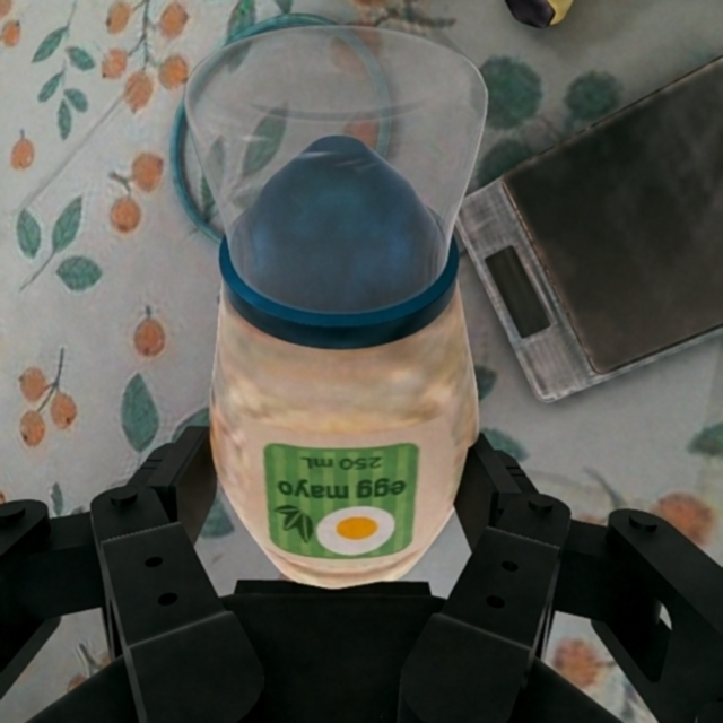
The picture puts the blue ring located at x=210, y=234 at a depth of 29.8cm.
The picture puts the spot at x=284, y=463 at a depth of 12.8cm.
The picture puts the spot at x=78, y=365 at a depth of 33.0cm.
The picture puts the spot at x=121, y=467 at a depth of 31.6cm.
